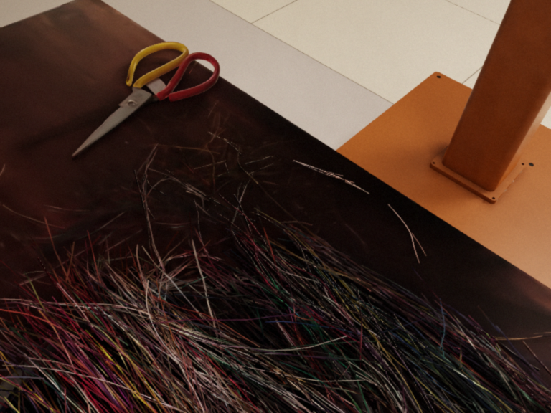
Question: How much distance separates the camera from the spot at (166,194)?
Answer: 53.9 cm

Question: i need the depth for the spot at (494,70)
Answer: 106.9 cm

Question: Compute the depth of the spot at (458,155) in camera coordinates.
Answer: 124.1 cm

Question: Does the camera see the spot at (404,87) from a shorter distance than the spot at (419,400)? Return a boolean.
Answer: False

Question: depth from camera for the spot at (531,3)
Answer: 95.4 cm

Question: Please verify whether the lens is less than 120 cm from the spot at (412,64). Return a boolean.
Answer: False

Question: Measure the spot at (404,87) to the spot at (412,64), straight line.
Answer: 15.3 cm

Question: Next, the distance between the spot at (419,400) and the spot at (531,3).
Answer: 81.6 cm

